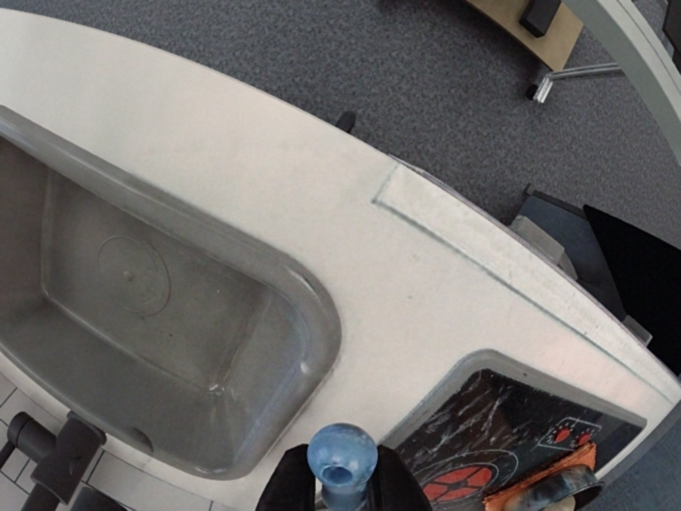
distance from camera to the orange towel at pixel x=585, y=455 ... 16.6 cm.
distance from camera to the point at x=605, y=59 ... 57.5 cm.
distance from camera to the silver pot at pixel x=556, y=486 ... 15.8 cm.
distance from camera to the point at x=406, y=78 ... 64.0 cm.
